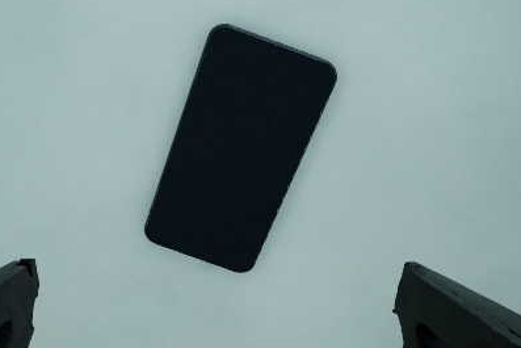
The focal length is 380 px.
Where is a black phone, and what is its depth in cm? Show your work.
Position in the image: (226, 174)
Endpoints: (199, 258), (278, 42)
Size in the image = √((278 - 199)² + (258 - 42)²) = 230 px
Real size ≈ 14.9 cm
Distance from the camera = focal length × real size / size in the image = 380 × 14.9 / 230 = 24.6 cm
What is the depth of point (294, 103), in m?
0.23
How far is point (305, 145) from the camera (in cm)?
23.2
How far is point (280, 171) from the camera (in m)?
0.24
